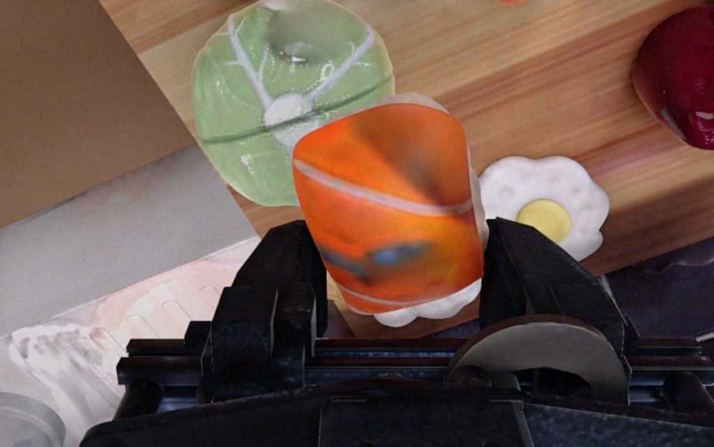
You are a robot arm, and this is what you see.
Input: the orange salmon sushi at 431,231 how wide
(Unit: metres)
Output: Approx. 0.035 metres
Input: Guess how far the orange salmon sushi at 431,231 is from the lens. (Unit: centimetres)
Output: Approx. 14.6 centimetres
